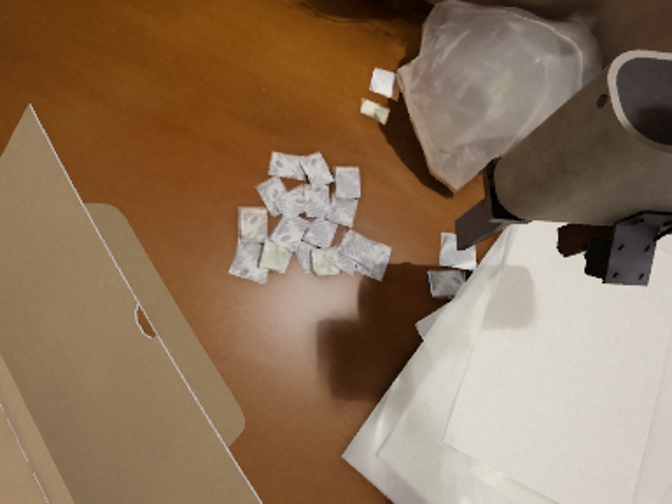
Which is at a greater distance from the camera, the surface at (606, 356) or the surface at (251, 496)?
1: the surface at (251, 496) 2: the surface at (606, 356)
2: the surface at (606, 356)

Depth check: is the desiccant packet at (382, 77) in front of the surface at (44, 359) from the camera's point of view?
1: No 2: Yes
1: No

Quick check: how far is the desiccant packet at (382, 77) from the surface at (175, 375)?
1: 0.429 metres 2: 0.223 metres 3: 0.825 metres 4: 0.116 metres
1: 0.429 metres

